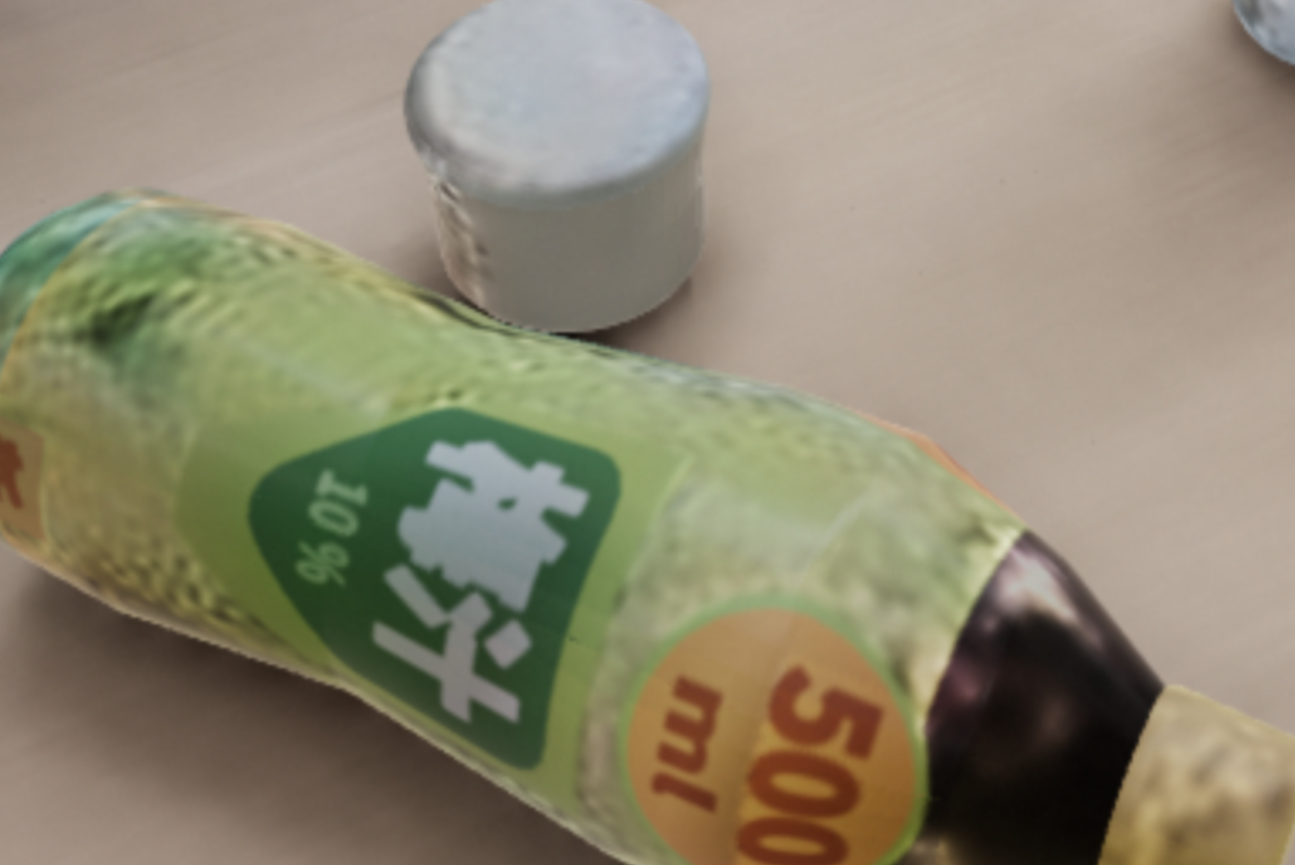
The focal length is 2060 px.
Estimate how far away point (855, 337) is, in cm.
37.5
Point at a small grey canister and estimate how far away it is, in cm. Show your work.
Pixel: (550, 269)
Endpoints: (441, 252), (708, 223)
Span in pixels = √((708 − 441)² + (252 − 223)²) = 269 px
True span ≈ 4.9 cm
Distance from the camera = focal length × true span / span in pixels = 2060 × 4.9 / 269 = 37.5 cm
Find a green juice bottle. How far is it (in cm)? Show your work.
Pixel: (215, 412)
Endpoints: (467, 765), (616, 350)
Span in pixels = √((616 − 467)² + (765 − 350)²) = 441 px
True span ≈ 6.0 cm
Distance from the camera = focal length × true span / span in pixels = 2060 × 6.0 / 441 = 28.0 cm
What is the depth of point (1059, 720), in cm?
25.7
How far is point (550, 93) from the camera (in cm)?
36.4
